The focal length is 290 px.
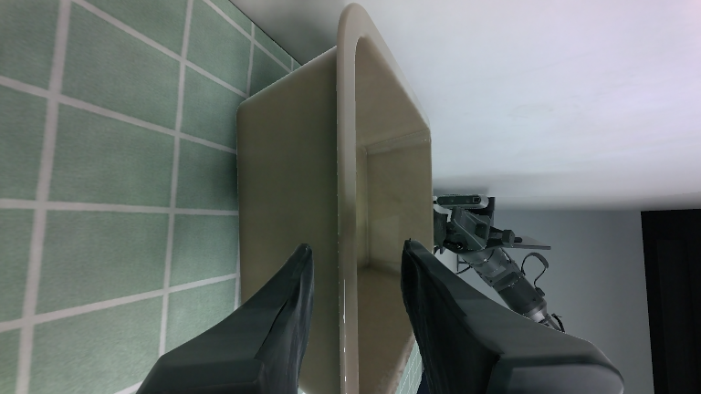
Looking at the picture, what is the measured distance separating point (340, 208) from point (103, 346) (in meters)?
0.112

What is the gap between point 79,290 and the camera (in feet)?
0.366

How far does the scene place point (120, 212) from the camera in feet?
0.408

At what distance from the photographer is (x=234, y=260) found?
18.4 centimetres

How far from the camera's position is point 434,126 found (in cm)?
43.6

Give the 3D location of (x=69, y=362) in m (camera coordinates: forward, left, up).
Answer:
(0.108, 0.105, -0.062)

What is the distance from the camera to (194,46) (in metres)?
0.158

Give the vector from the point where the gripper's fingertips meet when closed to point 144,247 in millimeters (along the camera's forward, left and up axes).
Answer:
(14, 99, 2)

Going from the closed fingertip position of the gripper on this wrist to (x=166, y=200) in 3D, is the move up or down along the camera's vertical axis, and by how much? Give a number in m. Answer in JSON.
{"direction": "up", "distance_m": 0.024}

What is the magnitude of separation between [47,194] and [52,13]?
0.216 feet

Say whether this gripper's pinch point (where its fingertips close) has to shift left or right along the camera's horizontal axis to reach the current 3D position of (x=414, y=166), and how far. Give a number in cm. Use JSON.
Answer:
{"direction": "right", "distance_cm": 8.3}

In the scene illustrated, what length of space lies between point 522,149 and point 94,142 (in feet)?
2.087

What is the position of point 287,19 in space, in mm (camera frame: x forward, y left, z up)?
(203, 44, 125)

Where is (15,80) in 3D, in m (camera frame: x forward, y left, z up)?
(0.097, 0.112, 0.039)

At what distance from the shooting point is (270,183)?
0.166 metres

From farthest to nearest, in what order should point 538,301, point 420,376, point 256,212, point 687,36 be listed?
1. point 420,376
2. point 538,301
3. point 687,36
4. point 256,212

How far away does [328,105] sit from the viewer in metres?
0.140

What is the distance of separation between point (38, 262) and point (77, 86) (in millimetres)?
66

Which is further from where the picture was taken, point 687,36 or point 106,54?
point 687,36

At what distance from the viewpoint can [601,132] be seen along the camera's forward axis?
453 mm

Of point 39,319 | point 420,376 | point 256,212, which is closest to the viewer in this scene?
point 39,319

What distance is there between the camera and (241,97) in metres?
0.191

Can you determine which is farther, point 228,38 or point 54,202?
point 228,38

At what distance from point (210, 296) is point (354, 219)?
10.2 centimetres

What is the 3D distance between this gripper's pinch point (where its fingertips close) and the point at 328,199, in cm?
3.6

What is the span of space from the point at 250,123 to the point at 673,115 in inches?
20.53

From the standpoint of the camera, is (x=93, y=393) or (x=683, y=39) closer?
(x=93, y=393)
